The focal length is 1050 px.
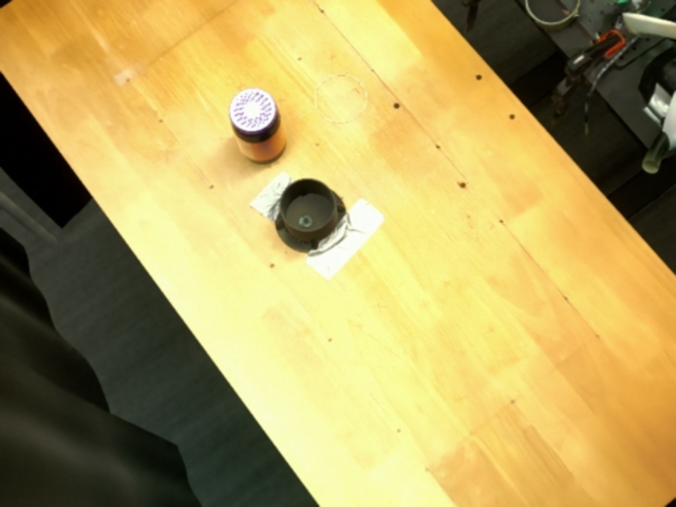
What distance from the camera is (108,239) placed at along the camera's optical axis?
244.8 cm

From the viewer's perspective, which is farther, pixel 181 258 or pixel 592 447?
pixel 181 258

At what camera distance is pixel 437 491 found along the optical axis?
4.655 ft

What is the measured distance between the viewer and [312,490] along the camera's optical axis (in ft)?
4.683

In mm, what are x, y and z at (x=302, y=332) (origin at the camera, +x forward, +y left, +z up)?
(1488, 50, -112)

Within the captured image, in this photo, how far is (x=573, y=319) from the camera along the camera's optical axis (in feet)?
4.836

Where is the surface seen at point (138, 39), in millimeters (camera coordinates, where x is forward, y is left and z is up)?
(1627, 310, 333)

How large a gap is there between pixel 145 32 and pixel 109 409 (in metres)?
1.008

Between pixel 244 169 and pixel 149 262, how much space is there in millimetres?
197

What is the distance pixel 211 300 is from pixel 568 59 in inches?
25.03

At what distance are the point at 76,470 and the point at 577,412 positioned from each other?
2.228 feet

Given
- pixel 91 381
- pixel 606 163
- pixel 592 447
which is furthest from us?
pixel 606 163

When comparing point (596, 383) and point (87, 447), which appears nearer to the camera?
point (596, 383)

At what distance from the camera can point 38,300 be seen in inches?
92.10

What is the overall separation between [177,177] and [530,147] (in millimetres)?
526

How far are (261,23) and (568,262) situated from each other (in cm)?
59.6

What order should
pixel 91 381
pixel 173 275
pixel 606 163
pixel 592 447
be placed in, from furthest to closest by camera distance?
pixel 606 163, pixel 91 381, pixel 173 275, pixel 592 447

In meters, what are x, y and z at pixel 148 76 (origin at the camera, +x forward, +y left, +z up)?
(1.609, 0.292, 0.272)

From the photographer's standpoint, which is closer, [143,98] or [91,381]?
[143,98]

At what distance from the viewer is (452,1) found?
2573mm

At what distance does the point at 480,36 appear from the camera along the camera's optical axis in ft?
8.345

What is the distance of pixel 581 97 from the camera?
2.487 metres

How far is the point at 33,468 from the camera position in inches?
46.24
